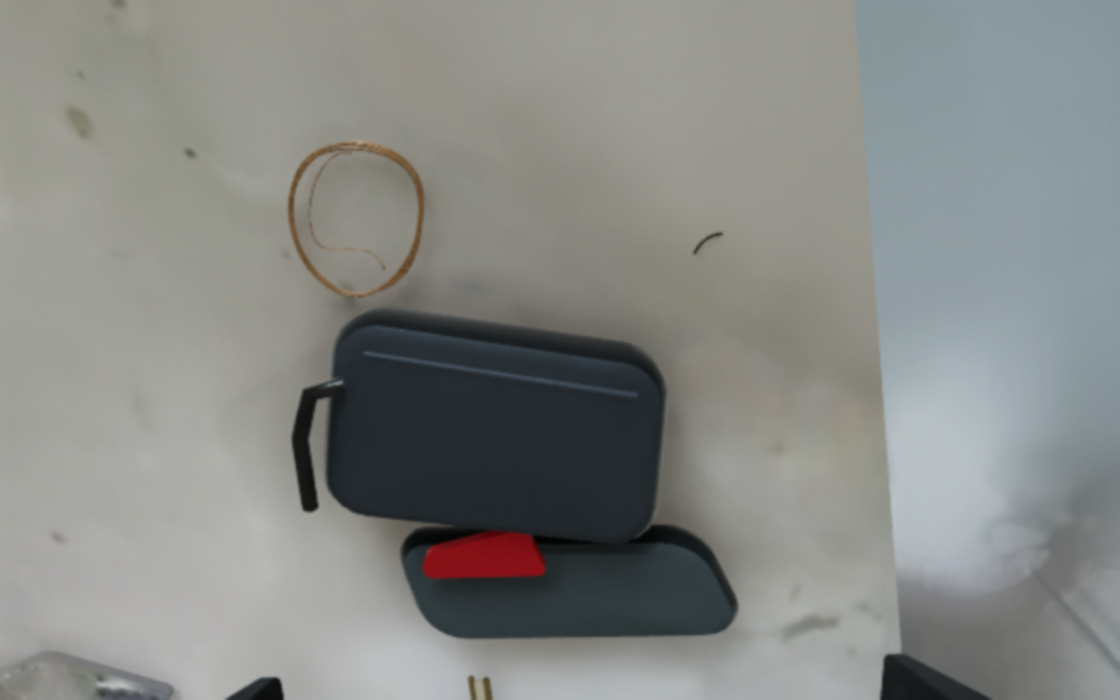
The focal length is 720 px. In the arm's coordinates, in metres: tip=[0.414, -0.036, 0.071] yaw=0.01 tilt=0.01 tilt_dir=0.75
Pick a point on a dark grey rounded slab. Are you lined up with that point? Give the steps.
Dark grey rounded slab: at (564, 587)
Where the gripper would land: (575, 554)
Offset right in the image ≈ -0.003 m
Offset up in the image ≈ -0.007 m
Image right, in the arm's axes = (cos(yaw), sin(yaw)) = (cos(0.01), sin(0.01)) = (1.000, 0.010)
Image up, in the arm's axes = (-sin(yaw), cos(yaw)) = (-0.010, 1.000)
Move = offset right × image right + offset up × image up = -0.003 × (1.000, 0.010) + (-0.007) × (-0.010, 1.000) = (-0.003, -0.007) m
Goal = tip + move = (0.414, -0.036) + (-0.003, -0.007) = (0.411, -0.043) m
Distance to move = √((-0.003)² + (-0.007)²) = 0.008 m
Lined up (within 0.02 m)? 0.008 < 0.02, so yes
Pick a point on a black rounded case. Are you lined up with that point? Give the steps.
Black rounded case: at (559, 415)
Where the gripper would land: (575, 554)
Offset right in the image ≈ -0.003 m
Offset up in the image ≈ 0.033 m
Image right, in the arm's axes = (cos(yaw), sin(yaw)) = (cos(0.01), sin(0.01)) = (1.000, 0.010)
Image up, in the arm's axes = (-sin(yaw), cos(yaw)) = (-0.010, 1.000)
Move = offset right × image right + offset up × image up = -0.003 × (1.000, 0.010) + 0.033 × (-0.010, 1.000) = (-0.003, 0.033) m
Goal = tip + move = (0.414, -0.036) + (-0.003, 0.033) = (0.411, -0.003) m
Distance to move = √((-0.003)² + 0.033²) = 0.033 m
Lined up (within 0.02 m)? 0.033 ≥ 0.02, so no
